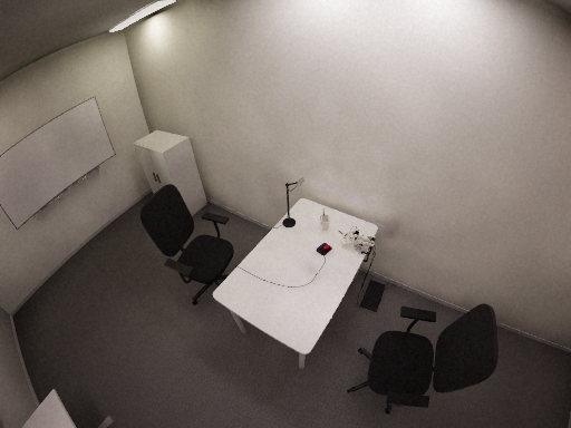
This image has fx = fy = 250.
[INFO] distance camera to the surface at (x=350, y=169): 1.86 meters
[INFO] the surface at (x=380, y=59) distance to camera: 1.23 meters
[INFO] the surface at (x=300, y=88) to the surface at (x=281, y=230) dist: 1.10 meters
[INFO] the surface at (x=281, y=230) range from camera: 1.99 meters
